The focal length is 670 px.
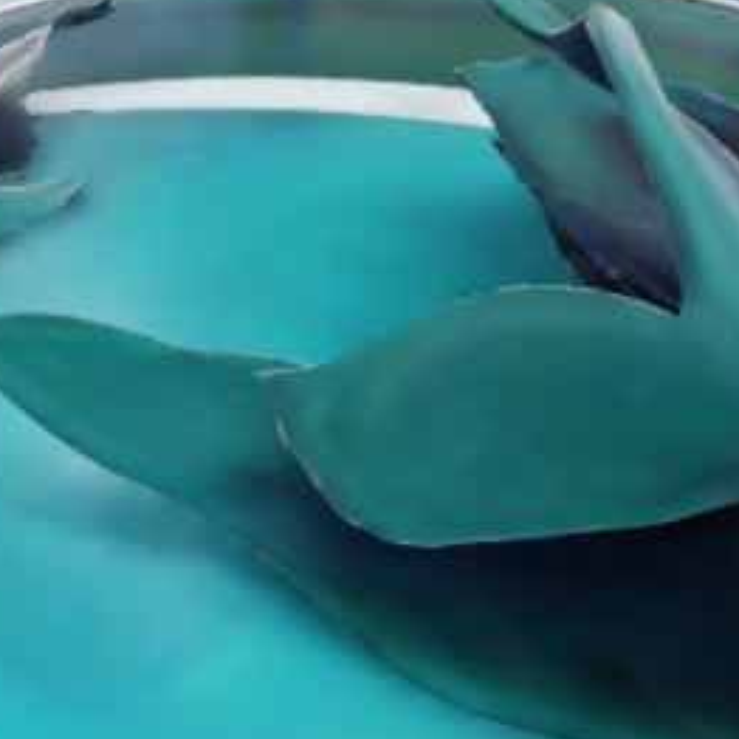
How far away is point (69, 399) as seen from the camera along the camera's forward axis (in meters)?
0.112

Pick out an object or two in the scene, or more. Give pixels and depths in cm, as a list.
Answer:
- crumpled sheet [531,455]: 7.4 cm

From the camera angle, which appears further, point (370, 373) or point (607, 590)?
point (607, 590)

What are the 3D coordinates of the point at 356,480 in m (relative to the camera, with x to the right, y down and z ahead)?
(-0.002, 0.013, 0.077)

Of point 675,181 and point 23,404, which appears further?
point 23,404

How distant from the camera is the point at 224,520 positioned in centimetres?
12.1

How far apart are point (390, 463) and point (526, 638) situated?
0.051 metres

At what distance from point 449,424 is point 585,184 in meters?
0.120

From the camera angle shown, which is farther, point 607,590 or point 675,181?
point 607,590

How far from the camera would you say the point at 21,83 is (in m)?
0.323

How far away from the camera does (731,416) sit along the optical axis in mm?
65

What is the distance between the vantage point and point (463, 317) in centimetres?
6.9

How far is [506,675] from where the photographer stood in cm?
10.5

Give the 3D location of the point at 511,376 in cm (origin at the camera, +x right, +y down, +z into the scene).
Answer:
(1.5, 0.1, 6.9)

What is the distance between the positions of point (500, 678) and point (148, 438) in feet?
0.245

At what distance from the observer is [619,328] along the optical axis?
64mm

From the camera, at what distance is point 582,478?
0.253ft

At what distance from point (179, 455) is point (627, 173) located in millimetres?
137
